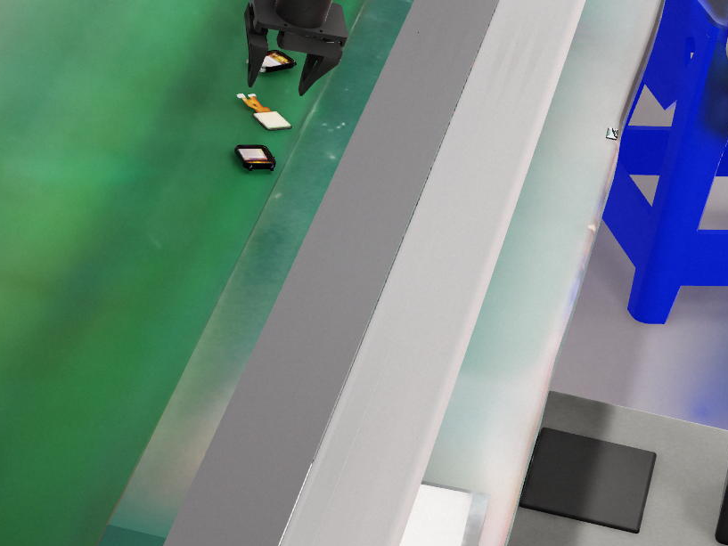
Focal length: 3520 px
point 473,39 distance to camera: 2.64 meters
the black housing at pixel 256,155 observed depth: 3.82 meters
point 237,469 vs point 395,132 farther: point 395,132
